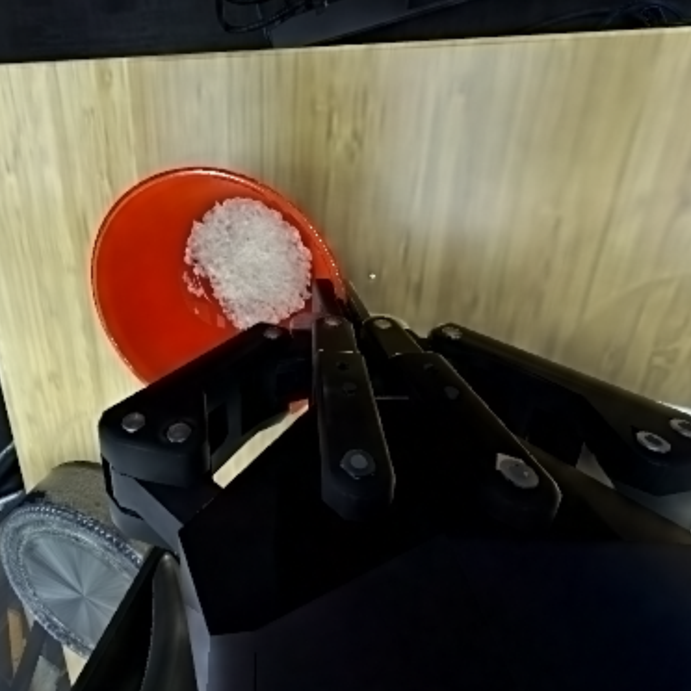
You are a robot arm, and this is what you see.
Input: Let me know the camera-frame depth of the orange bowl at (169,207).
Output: Maybe 16 centimeters.
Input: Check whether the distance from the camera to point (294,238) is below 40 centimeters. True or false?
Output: true
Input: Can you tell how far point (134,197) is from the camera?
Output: I'd estimate 14 centimeters.
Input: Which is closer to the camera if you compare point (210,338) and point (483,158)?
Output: Point (483,158), by the look of it.
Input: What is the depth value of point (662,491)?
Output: I'd say 10 centimeters.
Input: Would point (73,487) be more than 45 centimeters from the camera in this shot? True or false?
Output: false
